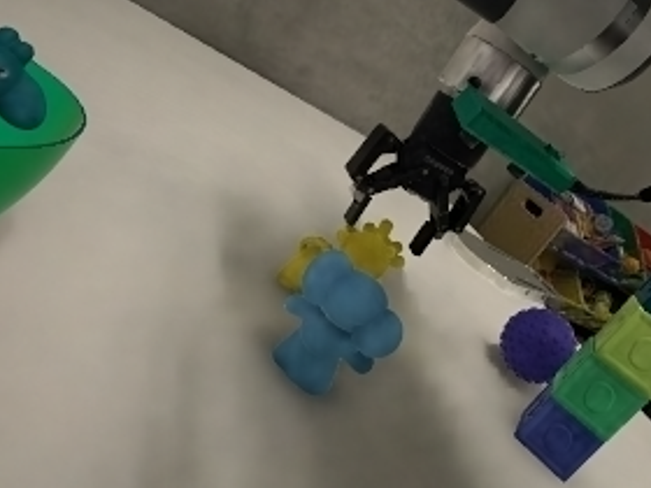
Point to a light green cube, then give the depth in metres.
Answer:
(645, 335), 0.328 metres

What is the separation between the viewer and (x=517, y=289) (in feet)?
2.514

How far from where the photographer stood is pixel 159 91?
65.3 centimetres

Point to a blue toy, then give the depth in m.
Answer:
[352, 333], 0.293 m

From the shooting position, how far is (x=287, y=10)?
1110mm

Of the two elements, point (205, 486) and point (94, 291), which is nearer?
point (205, 486)

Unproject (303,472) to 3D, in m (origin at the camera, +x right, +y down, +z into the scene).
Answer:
(-0.009, 0.123, 0.258)

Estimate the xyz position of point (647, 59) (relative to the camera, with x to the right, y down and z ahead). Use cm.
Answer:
(23.0, -13.2, 29.0)

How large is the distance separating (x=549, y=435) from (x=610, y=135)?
169.1 cm

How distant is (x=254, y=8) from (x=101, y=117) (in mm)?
747

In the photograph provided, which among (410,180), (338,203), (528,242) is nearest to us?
(410,180)

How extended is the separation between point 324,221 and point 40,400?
15.42 inches

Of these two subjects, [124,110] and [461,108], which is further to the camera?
[124,110]

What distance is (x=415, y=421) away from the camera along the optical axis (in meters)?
0.343

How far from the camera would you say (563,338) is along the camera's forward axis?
18.15 inches

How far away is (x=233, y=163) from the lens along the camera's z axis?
1.903ft

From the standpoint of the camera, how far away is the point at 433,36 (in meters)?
1.199

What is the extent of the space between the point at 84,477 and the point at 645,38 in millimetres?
402

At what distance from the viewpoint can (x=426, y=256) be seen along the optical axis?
2.274 feet
